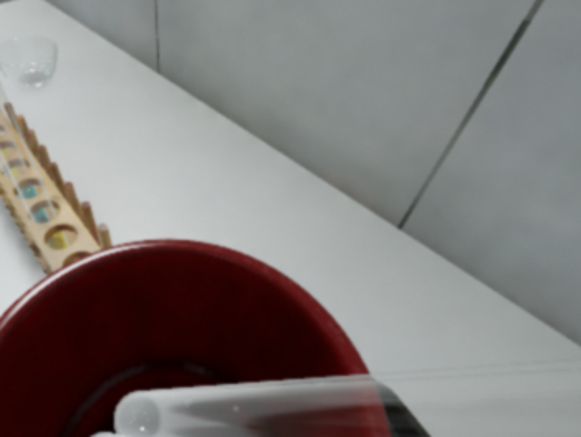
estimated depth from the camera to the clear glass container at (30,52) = 50.9 cm
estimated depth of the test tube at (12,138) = 20.4 cm
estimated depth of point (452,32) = 33.7 cm
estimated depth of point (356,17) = 37.0 cm
